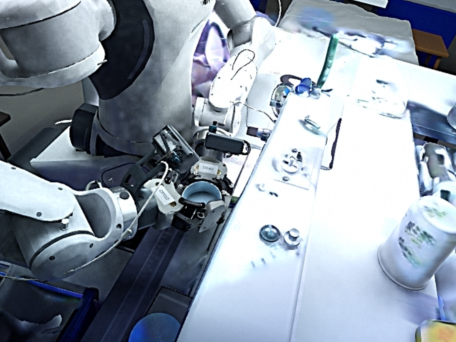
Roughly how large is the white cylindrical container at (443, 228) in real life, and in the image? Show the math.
Actual size ≈ 17.4 cm
Edge pixels: (391, 281), (450, 203)
Apparent size = √((450 - 391)² + (281 - 203)²) = 98 px
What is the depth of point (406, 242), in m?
0.621
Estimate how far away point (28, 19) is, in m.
0.434
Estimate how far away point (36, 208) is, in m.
0.406
